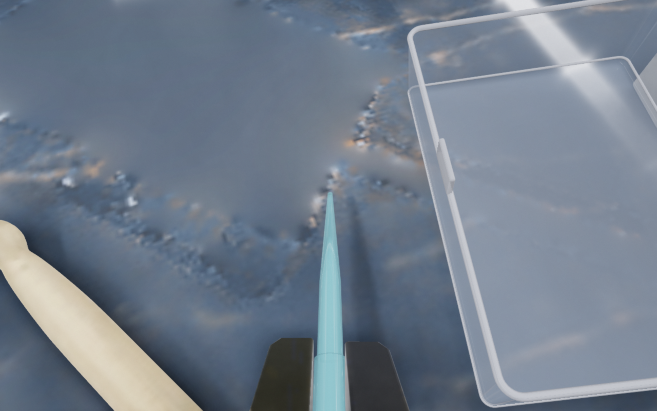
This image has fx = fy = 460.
1. What is the distance between the camera and point (165, 358), in centimetres? Reply in plain English.
The range from the camera to point (165, 358) is 13.8 centimeters.
2. Guess how far point (253, 258) is from the lens. Answer in centimetres. Reply in plain English.
The distance from the camera to point (253, 258) comes out to 15.4 centimeters.
3. Is point (291, 126) or is the wooden stick seen at (54, 294) the farther one from the camera? Reply in plain English.
Of point (291, 126) and the wooden stick seen at (54, 294), the one with the larger depth is point (291, 126).
4. Depth comparison between point (134, 335) and point (329, 140): which is farther? Reply in plain English.
Between point (134, 335) and point (329, 140), the object deeper in the scene is point (329, 140).
5. I want to know how far point (123, 234) is from the camera. Answer in centimetres. Reply in plain English.
The photo places point (123, 234) at a depth of 15.8 centimeters.
